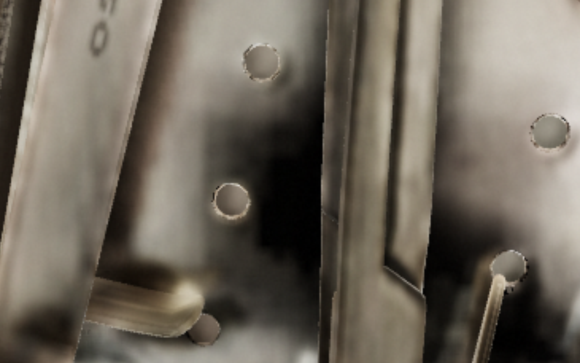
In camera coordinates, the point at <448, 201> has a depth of 13.0 centimetres.
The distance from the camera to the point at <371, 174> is 11.3 centimetres.
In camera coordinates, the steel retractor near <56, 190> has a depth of 12.0 centimetres.
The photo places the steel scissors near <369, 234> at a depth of 11.4 centimetres.
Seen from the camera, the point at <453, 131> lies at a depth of 12.7 centimetres.
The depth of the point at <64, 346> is 12.6 centimetres.
